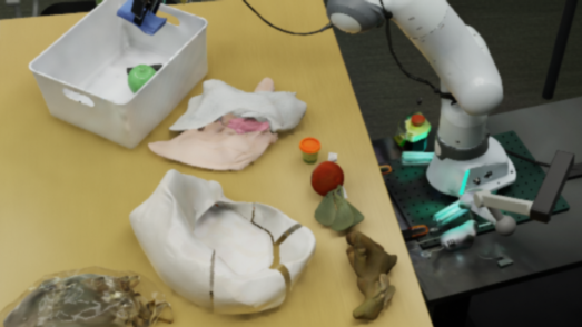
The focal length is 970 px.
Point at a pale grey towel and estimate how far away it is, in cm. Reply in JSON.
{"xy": [284, 117], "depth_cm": 241.0}
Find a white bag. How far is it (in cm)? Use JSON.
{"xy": [196, 266], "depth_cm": 200.0}
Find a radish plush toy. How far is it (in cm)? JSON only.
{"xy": [321, 177], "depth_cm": 225.0}
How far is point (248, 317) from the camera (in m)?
2.06
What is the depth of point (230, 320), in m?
2.05
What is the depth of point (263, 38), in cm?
271.1
